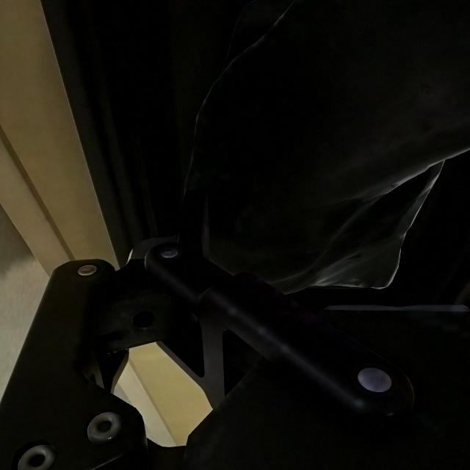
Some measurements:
[request] how far do my fingers have to go to hit the spot at 137,351, each way
Measure in meters. Reply in plain English.
[reply] That's 0.10 m left, 0.17 m down and 0.10 m forward.
[request] For the fingers to point straight at the spot at 81,231, how much horizontal and vertical travel is needed, in meters? Reply in plain English.
[reply] Needs 0.11 m left and 0.05 m down to point at the spot at 81,231.
[request] How far do I need to slide sideways to line up with the spot at 465,181, in meters? Reply in plain English.
[reply] Maybe 0.06 m right.
